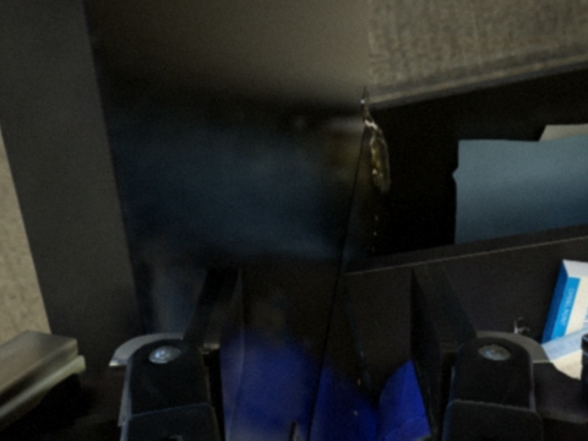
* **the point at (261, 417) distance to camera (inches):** 10
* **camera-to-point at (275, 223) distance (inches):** 11
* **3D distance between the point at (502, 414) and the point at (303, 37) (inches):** 11
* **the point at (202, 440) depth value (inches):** 3
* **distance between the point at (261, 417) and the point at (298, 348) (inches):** 3
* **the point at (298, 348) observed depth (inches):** 13
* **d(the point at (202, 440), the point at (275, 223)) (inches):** 7
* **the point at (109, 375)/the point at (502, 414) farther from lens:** point at (109, 375)
